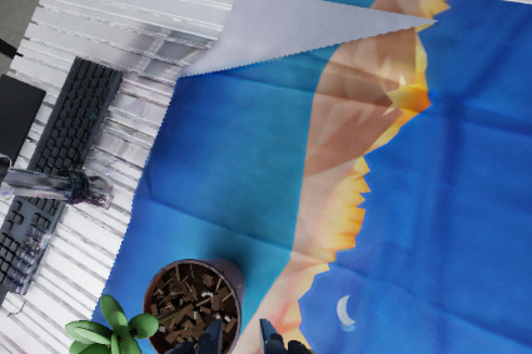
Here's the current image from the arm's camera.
Next target the plant located at (x=185, y=290): what gripper-frame move gets the fingertips there in metres? Answer in JSON. Count right and down and forward as positive. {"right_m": -0.060, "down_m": -0.020, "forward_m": 0.034}
How far must I push the gripper forward so the fingertips line up with the black keyboard located at (x=81, y=128) in metres? Answer in JSON. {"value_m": 0.167}
Before approaching the black keyboard located at (x=81, y=128), how far must I move horizontally and vertically to be lined up in metres? Answer in JSON. Count right and down as positive. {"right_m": -0.294, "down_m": -0.266}
In a straight line, how far is pixel (x=493, y=287) from the fingertips in metres? Answer in JSON. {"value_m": 0.305}
left or right of the jaws: pixel (x=154, y=255)
Answer in JSON. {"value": "left"}
